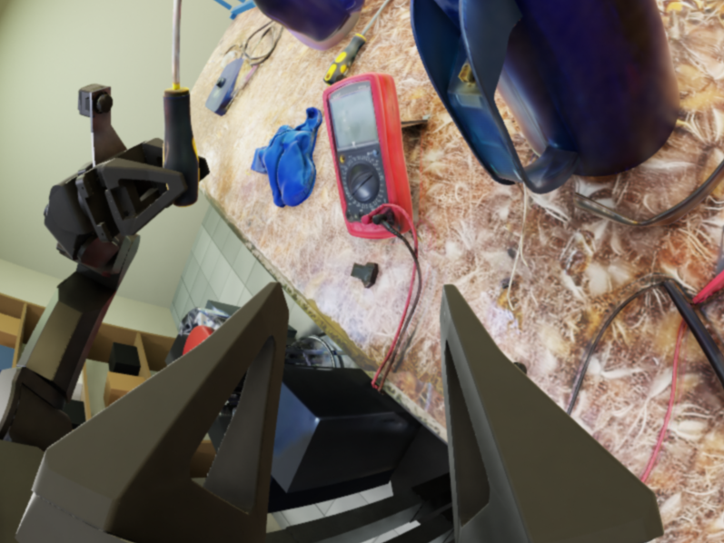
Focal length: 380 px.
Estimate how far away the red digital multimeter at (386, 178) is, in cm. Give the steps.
Actual size ≈ 16.8 cm
Edge pixels: (367, 71), (397, 236)
Size in the image = √((397 − 367)² + (236 − 71)²) = 168 px
Distance = focal length × actual size / size in the image = 380 × 16.8 / 168 = 38.0 cm
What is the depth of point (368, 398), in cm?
107.1
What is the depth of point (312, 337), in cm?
165.9
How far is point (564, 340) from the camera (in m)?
0.279
